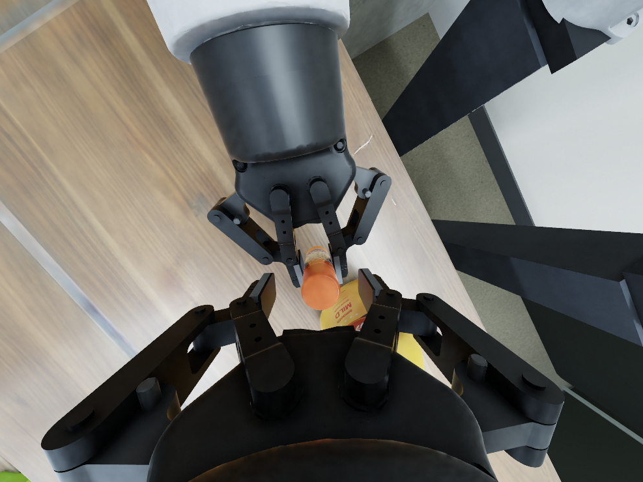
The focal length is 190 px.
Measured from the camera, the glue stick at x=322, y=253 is 195 millimeters away.
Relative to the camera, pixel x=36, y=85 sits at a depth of 239 millimeters.
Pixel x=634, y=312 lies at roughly 313 millimeters from the camera.
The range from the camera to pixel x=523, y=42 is 254 millimeters.
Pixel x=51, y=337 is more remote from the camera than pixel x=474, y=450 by 244 millimeters.
